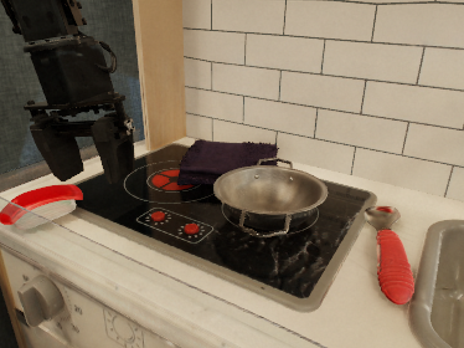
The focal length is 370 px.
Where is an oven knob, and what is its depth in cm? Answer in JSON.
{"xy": [36, 297], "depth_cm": 31.5}
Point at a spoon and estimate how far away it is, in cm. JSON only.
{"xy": [381, 216], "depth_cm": 34.5}
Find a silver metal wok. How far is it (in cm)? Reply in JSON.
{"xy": [240, 193], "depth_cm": 35.8}
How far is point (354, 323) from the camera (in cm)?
23.1
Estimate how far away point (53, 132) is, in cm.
30.5
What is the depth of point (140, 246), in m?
0.298
